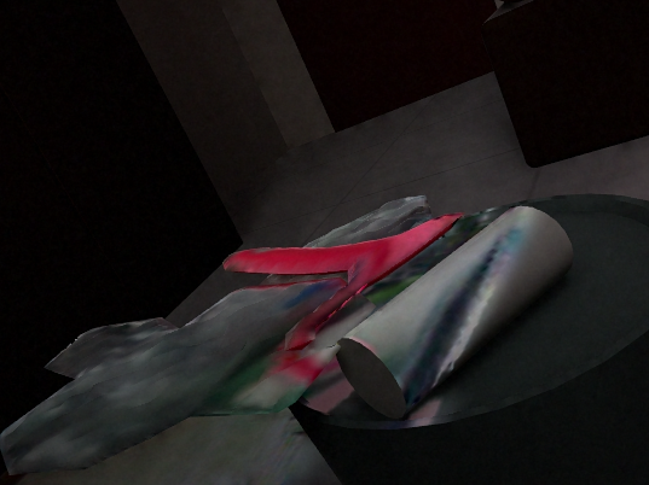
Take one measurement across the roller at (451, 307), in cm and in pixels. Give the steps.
Physical size ≈ 12.2 cm
Endpoints: (356, 391), (553, 219)
Size in pixels = √((553 − 356)² + (391 − 219)²) = 262 px
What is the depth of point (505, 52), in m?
1.284
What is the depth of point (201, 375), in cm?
32.1
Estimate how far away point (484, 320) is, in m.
0.273
